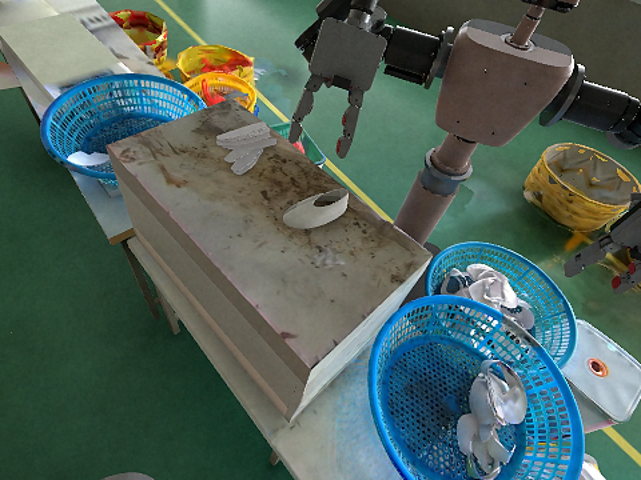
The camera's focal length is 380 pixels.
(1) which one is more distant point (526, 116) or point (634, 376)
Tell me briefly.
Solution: Point (634, 376) is more distant.
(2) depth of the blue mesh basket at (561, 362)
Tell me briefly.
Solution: 52.3 inches.
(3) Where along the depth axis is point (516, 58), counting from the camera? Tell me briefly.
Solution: Estimated at 38.4 inches.
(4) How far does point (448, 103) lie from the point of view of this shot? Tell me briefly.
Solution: About 44.0 inches.
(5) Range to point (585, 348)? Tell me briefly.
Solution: 59.2 inches from the camera.
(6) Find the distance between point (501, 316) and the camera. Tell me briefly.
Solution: Approximately 44.5 inches.
